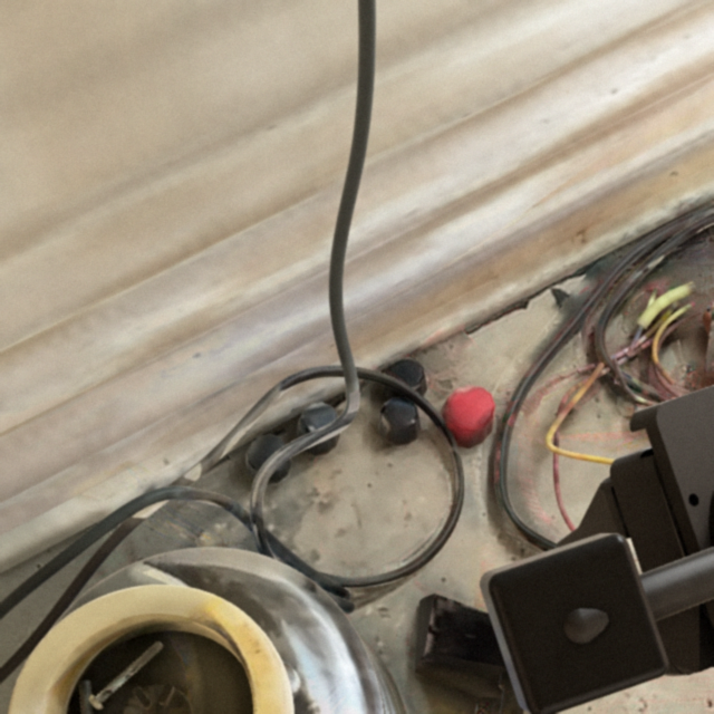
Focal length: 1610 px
[request] Can you estimate how far the red knob at [475, 407] is from the dark grey power cord at [365, 105] (inches)?
[reply] 11.0 in
[request] The red knob at [475, 407] — depth (inches)?
[reply] 31.9 in
[request] Which of these two is further from the camera: point [691, 359], the dark grey power cord at [365, 105]?
[reply] Point [691, 359]
[request] Say how far point [304, 666] is from point [691, 359]. [inches]
[reply] 12.1 in
[request] Which of these is closer to the viewer: point [304, 666] or point [296, 508]?
[reply] Point [304, 666]
